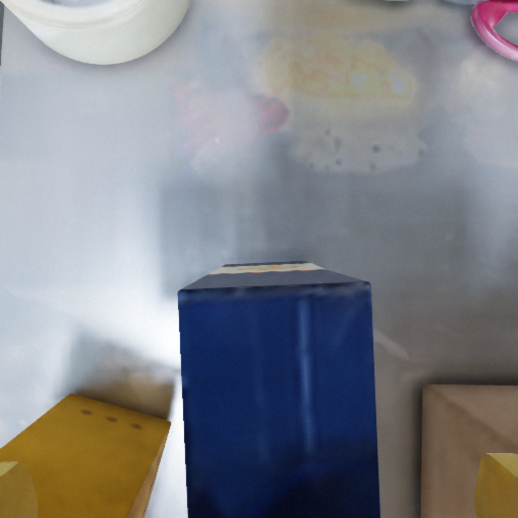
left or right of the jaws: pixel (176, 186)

From what I can see, left.

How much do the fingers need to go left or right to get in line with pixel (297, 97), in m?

0.022 metres to the right or so.

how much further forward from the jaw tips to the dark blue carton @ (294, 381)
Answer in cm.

Estimated 2.5 centimetres.

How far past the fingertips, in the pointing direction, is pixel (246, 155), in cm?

20.4 centimetres in the pointing direction.

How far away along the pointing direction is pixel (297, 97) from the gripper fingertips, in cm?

Approximately 21.6 centimetres.

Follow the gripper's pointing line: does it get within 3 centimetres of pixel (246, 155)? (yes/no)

yes

